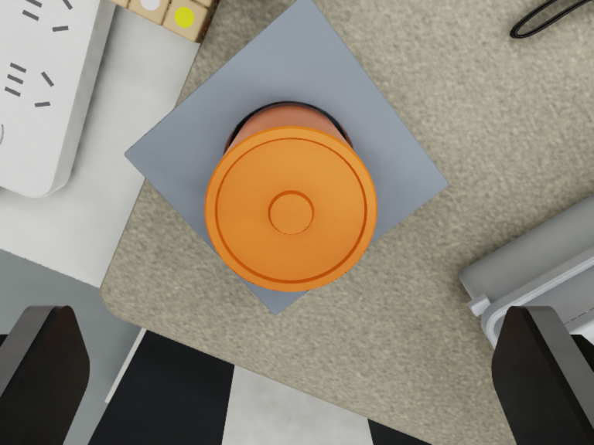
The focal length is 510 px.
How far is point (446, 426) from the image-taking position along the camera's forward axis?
33.4 cm

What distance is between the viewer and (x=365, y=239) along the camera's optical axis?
14.4 centimetres

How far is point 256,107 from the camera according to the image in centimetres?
19.2

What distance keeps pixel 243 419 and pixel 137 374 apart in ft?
1.978

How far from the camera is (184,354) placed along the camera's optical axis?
28.37 inches

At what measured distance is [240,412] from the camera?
116.8cm

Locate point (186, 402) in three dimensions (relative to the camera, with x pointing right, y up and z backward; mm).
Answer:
(-138, -227, -636)

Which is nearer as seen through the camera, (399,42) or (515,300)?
(515,300)

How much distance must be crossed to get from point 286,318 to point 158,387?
0.396 metres

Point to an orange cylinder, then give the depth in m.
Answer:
[264, 230], 0.144 m

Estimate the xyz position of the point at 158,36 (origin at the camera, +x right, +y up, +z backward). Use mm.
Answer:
(-82, 111, -301)

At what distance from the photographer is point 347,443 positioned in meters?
1.201

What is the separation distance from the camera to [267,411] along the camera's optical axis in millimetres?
1168

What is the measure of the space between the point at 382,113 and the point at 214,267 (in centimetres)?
14.8

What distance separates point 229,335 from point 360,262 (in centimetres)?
9.2

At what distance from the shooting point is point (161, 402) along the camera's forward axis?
614mm

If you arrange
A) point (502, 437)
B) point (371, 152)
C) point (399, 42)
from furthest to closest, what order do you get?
point (502, 437), point (399, 42), point (371, 152)

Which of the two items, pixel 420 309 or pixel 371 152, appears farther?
pixel 420 309
